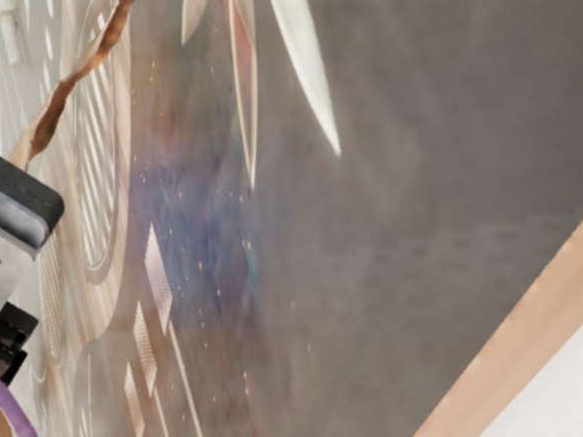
**Question:** Estimate the distance between the camera and the cloth near column 22, row 155. Roughly is fine.
**Answer:** Estimated at 0.51 meters.

**Question:** Need to know if the spot at pixel column 260, row 135 is further from the camera than the spot at pixel column 369, row 51.
**Answer:** yes

**Question:** I need to know which of the spot at pixel column 283, row 39 and the spot at pixel column 222, row 78 is farther from the camera.
**Answer:** The spot at pixel column 222, row 78 lies farther out.

**Question:** Where along the depth axis is the spot at pixel column 274, row 244, counting from the camera? Roughly is fine.
**Answer:** Somewhere near 0.53 meters.

**Question:** how far is the cloth near column 22, row 155 from the spot at pixel column 369, row 51 in real life
Roughly is fine.
**Answer:** Just about 0.19 meters.

**Question:** Give me the depth of the spot at pixel column 311, row 154. Roughly is fine.
**Answer:** About 0.46 meters.

**Question:** What is the true 3D distance from the spot at pixel column 283, row 39 to the spot at pixel column 260, row 135? Roughly is fine.
**Answer:** roughly 0.06 meters

**Question:** Can you measure the spot at pixel column 548, row 203 to the spot at pixel column 222, row 78? Roughly is fine.
**Answer:** Estimated: 0.30 meters.

